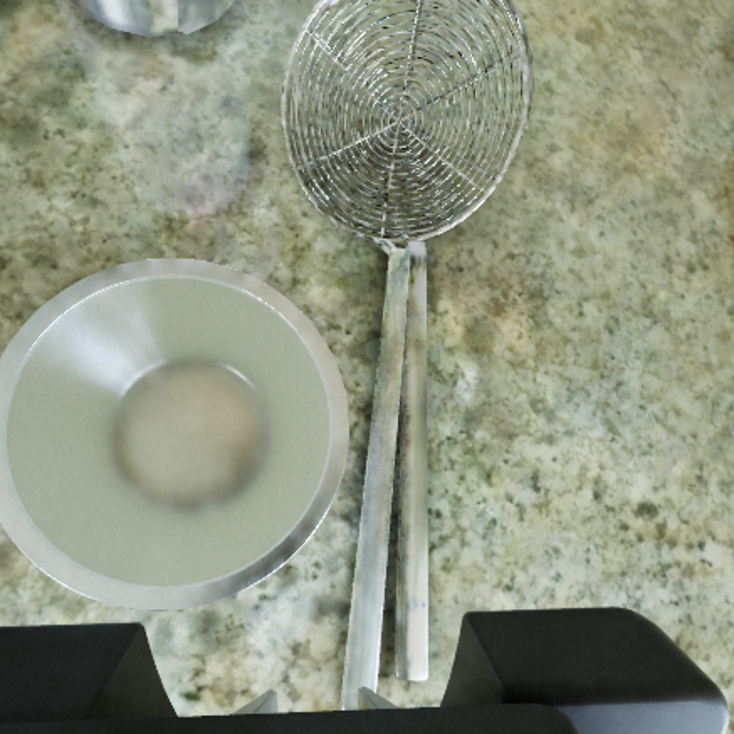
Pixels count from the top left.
Could you tell me the side and height adjustment to line the gripper up with the spot at (575, 54) (millimetres)?
=> 186 to the right / 280 up
In this picture, the silver utensil seen at (370, 590) is left of the gripper or right?
=> right
Does reaching the dish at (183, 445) mean moving the hand left or right?
=> left
Estimate the distance from the fingertips to the steel skimmer seen at (415, 498). [millimetres] Just the number.
=> 112
In this picture, the spot at (232, 210) is left of the gripper or right?
=> left
